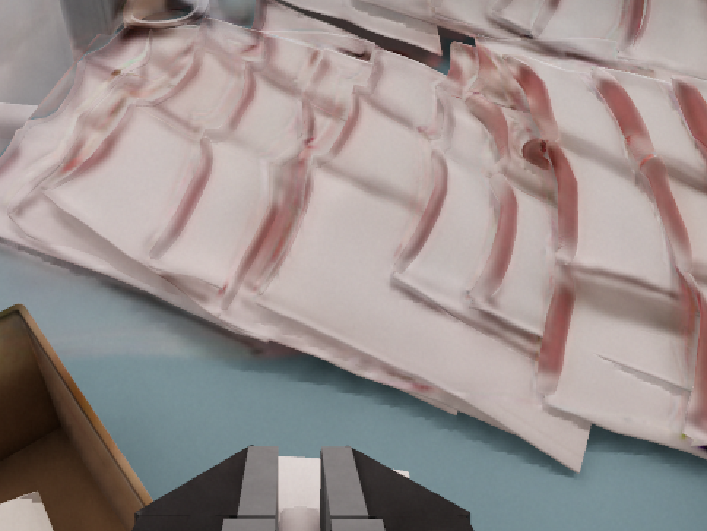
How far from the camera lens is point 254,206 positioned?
532 mm

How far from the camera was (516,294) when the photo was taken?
0.494 metres

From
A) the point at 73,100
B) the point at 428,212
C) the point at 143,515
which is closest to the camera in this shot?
the point at 143,515

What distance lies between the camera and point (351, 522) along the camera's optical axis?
0.129 meters

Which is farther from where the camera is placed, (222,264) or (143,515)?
(222,264)

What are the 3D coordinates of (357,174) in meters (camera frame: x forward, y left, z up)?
(0.518, -0.002, 0.057)

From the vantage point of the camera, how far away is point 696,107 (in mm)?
598

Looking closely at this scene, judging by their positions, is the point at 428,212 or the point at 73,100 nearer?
the point at 428,212

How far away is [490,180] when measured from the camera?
0.524 m

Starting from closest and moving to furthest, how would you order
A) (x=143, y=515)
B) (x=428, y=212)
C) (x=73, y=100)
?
1. (x=143, y=515)
2. (x=428, y=212)
3. (x=73, y=100)

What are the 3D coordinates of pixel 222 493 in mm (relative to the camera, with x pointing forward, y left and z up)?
(141, 23, -39)

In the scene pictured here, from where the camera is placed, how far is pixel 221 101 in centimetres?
61.0

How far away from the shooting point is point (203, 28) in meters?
0.706

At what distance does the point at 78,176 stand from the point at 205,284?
0.130 metres

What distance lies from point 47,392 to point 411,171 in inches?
10.28

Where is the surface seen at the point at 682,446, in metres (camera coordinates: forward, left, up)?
(0.486, -0.186, -0.102)

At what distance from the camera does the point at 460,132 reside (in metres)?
0.572

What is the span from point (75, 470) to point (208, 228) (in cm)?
16.5

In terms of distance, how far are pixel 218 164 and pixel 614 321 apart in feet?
0.870

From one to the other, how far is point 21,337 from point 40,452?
0.090m

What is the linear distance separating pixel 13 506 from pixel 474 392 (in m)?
0.254

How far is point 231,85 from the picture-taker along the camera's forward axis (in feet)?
2.059
